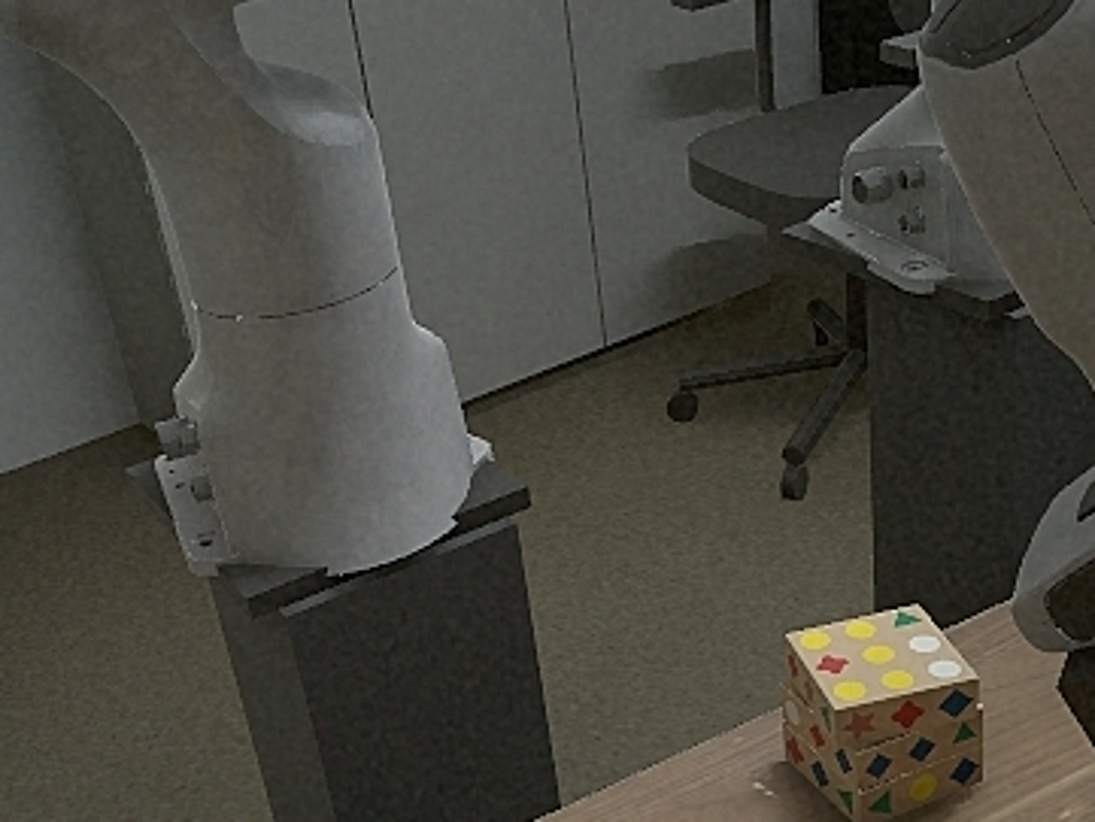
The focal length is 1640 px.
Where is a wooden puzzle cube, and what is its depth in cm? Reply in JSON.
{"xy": [887, 702], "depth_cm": 61.3}
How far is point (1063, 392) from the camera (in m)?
1.056
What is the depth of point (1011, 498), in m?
1.077
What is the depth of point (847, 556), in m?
2.443
